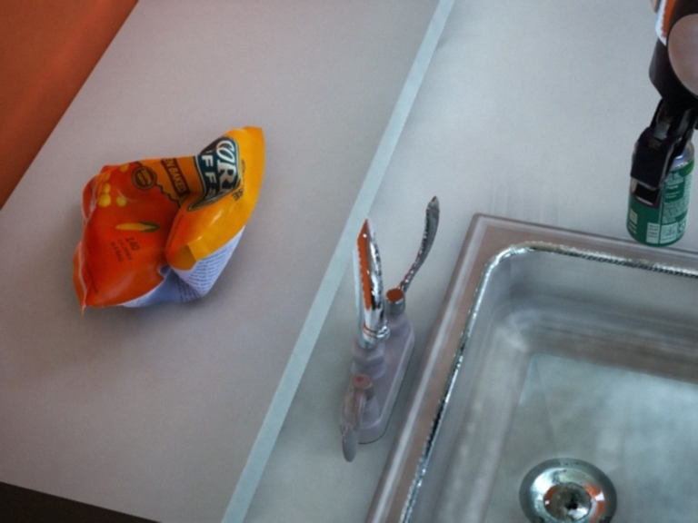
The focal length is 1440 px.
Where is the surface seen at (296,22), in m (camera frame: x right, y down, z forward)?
(-0.032, -0.145, 0.873)

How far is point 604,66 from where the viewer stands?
1632 mm

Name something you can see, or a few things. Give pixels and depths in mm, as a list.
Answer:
- faucet handle [363,394]: 1234 mm
- faucet spout [369,260]: 1109 mm

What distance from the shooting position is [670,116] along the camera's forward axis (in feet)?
4.029

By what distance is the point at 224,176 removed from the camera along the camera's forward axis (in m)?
0.692

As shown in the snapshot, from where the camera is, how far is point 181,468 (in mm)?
639

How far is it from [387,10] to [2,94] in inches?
9.51

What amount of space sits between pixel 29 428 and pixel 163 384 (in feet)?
0.211

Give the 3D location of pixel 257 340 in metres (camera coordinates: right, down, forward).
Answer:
(-0.044, 0.038, 0.690)

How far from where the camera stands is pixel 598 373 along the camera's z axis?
1461 mm

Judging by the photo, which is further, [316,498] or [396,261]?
[396,261]

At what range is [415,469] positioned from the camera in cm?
125.5

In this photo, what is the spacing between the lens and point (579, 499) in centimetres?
136.6

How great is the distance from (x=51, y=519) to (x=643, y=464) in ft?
4.413

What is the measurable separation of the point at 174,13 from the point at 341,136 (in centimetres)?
16.9

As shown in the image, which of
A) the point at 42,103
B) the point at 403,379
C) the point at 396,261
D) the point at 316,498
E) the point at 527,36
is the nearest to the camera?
the point at 42,103

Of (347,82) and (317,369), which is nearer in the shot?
(347,82)

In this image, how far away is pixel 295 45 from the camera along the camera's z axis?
33.71 inches
